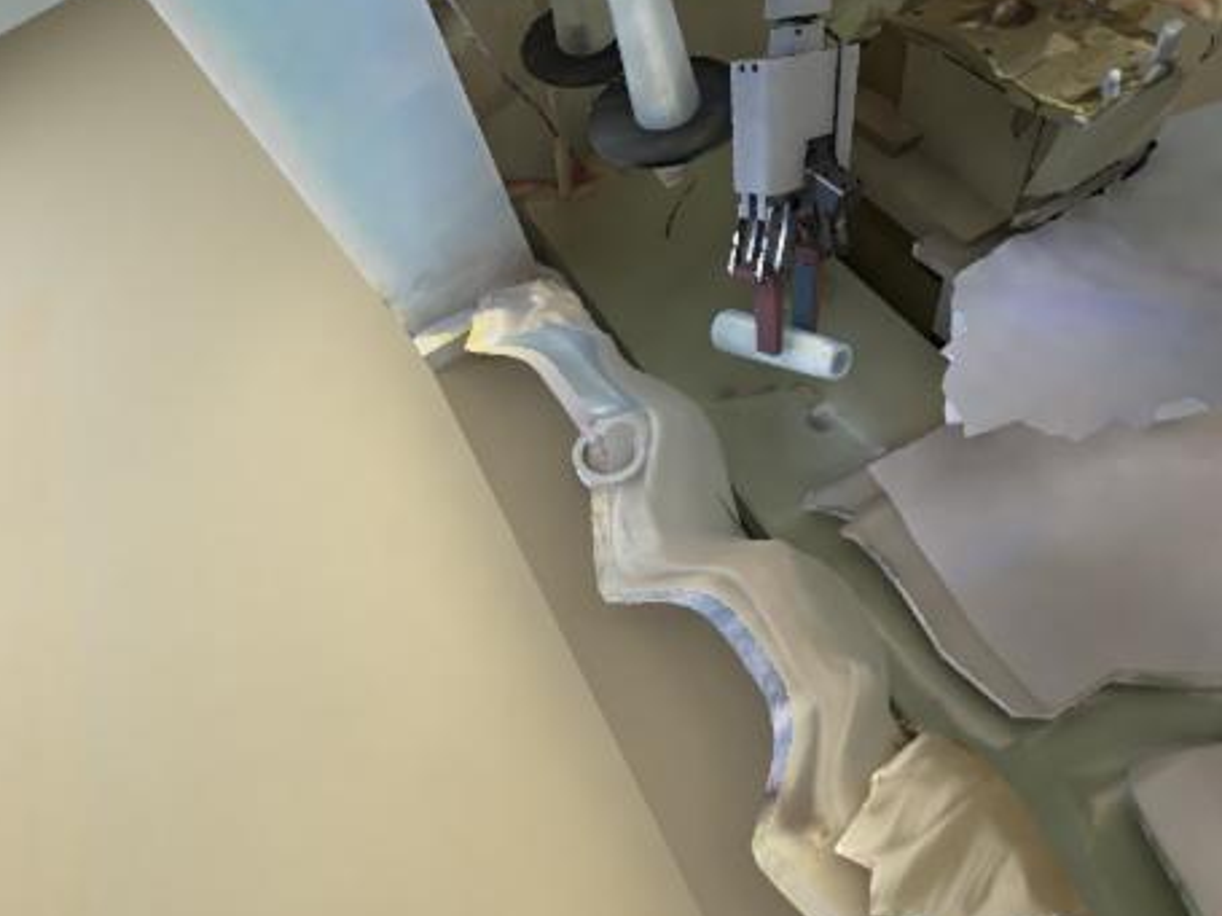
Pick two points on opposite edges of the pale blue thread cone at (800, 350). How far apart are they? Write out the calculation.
Physical size ≈ 11.9 cm
Opposite edges: (712, 325), (848, 365)
Size in the image = √((848 - 712)² + (365 - 325)²) = 142 px
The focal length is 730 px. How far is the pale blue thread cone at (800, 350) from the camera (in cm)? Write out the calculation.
Distance = focal length · physical size / size in the image = 730 · 11.9 / 142 = 61.2 cm
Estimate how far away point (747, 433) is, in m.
0.686
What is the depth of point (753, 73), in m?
0.463
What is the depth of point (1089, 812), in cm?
48.7
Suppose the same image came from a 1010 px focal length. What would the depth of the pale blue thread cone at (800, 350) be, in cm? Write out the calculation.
Distance = focal length · physical size / size in the image = 1010 · 11.9 / 142 = 84.6 cm
